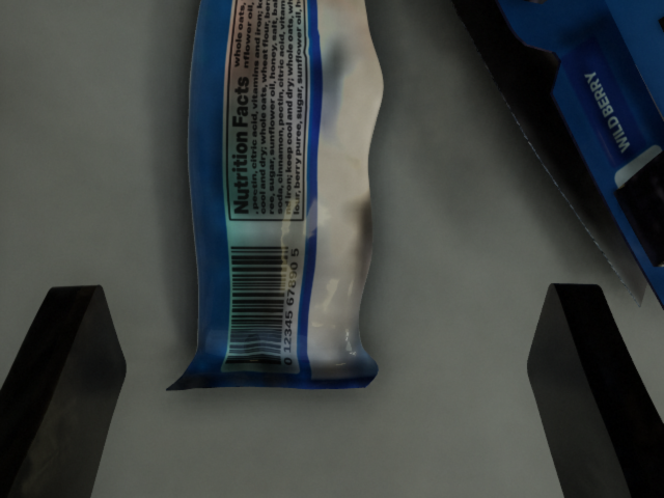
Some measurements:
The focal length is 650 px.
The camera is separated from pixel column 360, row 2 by 0.167 m.
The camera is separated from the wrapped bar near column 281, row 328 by 0.164 m.
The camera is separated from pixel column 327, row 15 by 0.163 m.
